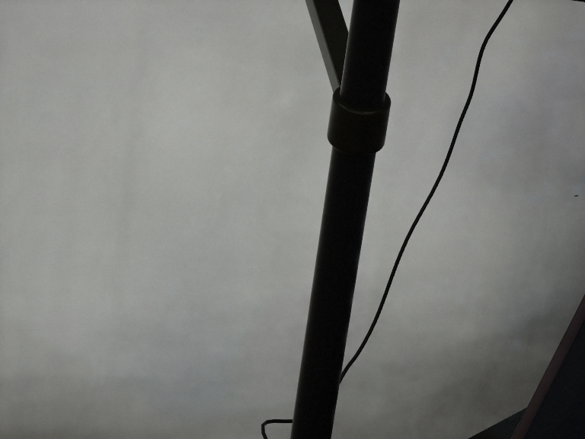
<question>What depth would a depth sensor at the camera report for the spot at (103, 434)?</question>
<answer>258 centimeters</answer>
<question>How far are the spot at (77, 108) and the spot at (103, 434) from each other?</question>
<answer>44 centimeters</answer>
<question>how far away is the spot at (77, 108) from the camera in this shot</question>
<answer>232 centimeters</answer>
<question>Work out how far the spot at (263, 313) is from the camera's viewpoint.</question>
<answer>252 centimeters</answer>
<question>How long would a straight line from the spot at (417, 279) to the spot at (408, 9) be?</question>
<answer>35 centimeters</answer>
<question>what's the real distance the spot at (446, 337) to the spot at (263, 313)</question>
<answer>22 centimeters</answer>
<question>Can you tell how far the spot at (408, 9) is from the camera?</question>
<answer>232 centimeters</answer>
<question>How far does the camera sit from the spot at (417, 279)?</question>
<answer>253 centimeters</answer>
